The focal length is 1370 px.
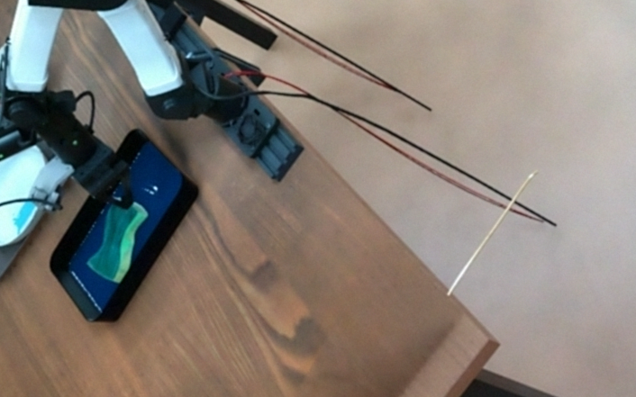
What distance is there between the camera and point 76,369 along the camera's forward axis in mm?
2088

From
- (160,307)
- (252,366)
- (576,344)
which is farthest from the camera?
(576,344)

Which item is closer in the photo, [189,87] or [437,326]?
[437,326]

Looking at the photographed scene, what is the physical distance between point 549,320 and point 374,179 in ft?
1.847

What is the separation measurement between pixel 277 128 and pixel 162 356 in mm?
368

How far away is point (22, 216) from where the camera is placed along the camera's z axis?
230.4 cm

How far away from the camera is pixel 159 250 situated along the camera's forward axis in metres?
2.026

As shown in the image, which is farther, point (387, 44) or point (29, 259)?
point (387, 44)

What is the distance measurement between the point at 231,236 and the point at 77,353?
34.5 cm

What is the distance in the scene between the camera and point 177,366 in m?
1.934

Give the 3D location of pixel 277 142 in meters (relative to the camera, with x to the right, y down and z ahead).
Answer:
(-0.056, -0.078, 1.909)

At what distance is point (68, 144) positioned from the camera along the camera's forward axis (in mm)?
1922

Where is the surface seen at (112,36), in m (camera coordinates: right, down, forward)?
(-0.349, -0.275, 2.308)

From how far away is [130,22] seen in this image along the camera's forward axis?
69.17 inches

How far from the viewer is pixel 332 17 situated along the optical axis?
10.224ft

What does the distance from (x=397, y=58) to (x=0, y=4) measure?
850mm

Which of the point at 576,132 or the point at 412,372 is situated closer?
the point at 412,372

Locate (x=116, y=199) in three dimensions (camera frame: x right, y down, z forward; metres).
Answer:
(-0.292, 0.001, 1.979)

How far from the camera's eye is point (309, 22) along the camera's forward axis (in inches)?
124.63

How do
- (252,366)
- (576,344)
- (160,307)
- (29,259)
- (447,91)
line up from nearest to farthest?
1. (252,366)
2. (160,307)
3. (29,259)
4. (576,344)
5. (447,91)

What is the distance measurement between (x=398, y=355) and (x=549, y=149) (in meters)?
1.017

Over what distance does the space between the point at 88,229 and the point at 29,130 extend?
0.319 metres

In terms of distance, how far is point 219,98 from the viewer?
188.2cm
